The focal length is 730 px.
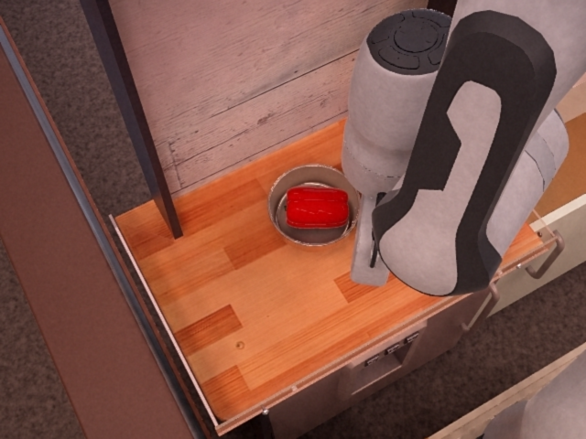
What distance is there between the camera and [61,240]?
58.9 centimetres

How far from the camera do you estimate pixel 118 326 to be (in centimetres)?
55.7

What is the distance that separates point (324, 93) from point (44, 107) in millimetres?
805

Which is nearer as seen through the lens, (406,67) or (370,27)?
(406,67)

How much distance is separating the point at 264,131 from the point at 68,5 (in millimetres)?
988

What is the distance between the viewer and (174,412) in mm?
527

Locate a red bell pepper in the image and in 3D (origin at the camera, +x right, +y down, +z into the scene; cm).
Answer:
[327, 207], at (3.7, -1.3, 77.9)

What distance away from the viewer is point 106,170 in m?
1.43

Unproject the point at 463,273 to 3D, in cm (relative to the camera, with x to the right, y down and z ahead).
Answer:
(11.9, 3.8, 51.0)

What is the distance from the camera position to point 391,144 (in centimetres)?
58.5

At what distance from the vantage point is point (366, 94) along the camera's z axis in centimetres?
55.6

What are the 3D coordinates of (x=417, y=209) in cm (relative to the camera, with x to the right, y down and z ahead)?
(8.4, -0.6, 49.0)

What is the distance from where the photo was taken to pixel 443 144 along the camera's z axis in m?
0.43

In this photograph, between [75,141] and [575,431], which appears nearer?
[575,431]

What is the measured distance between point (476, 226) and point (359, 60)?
16.5cm

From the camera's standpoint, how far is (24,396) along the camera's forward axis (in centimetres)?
122.8

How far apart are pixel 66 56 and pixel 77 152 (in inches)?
9.71

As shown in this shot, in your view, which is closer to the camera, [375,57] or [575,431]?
[575,431]
